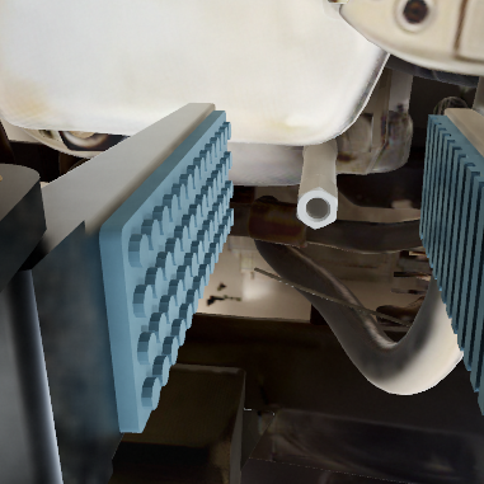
in-plane offset from the gripper axis to the grey box spanner ... 0.001 metres to the left / 0.025 metres down
side shift to align with the point at (333, 75) ... 0.001 metres to the right
sideways and up-down fingertip shift to the point at (304, 24) ... 0.007 metres to the left / 0.021 metres up
gripper move to the point at (188, 95) (L/R, U/D, F/B) ... 0.041 metres to the left / 0.001 metres up / 0.080 metres forward
the point at (333, 75) range from camera ... 0.189 metres
the point at (333, 75) vertical displacement from gripper boresight, wrist camera ... 0.007 metres up
forward gap from the jaw tips along the approach axis to the grey box spanner ... 0.068 metres
